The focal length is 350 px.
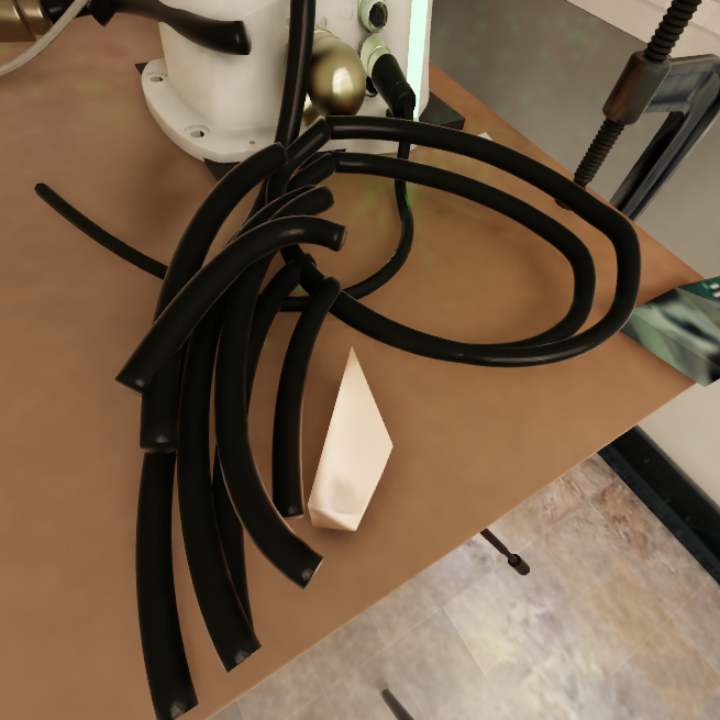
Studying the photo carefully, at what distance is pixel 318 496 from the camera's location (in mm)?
103

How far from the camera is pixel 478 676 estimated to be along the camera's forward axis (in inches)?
25.55

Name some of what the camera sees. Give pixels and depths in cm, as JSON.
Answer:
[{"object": "white angular wedge", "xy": [354, 464], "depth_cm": 11.1}]

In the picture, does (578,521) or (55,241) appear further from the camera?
(578,521)

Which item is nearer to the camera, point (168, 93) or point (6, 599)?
point (6, 599)

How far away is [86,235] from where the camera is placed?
22.3cm

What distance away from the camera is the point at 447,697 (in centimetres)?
62.2

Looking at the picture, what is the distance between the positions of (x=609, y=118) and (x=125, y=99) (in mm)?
329

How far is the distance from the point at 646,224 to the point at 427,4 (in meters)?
0.304

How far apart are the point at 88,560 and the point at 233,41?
259mm

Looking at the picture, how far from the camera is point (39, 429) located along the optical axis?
0.148 metres

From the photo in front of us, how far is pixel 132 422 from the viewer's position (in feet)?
0.500

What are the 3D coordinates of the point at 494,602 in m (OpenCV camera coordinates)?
(0.347, 0.636, 0.751)

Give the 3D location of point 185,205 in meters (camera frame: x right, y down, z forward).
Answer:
(-0.105, -0.083, 0.247)

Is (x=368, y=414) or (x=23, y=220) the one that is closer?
(x=368, y=414)

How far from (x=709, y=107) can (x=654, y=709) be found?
1139 mm

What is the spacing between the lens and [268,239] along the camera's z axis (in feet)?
0.570

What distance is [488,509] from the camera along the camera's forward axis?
137 mm
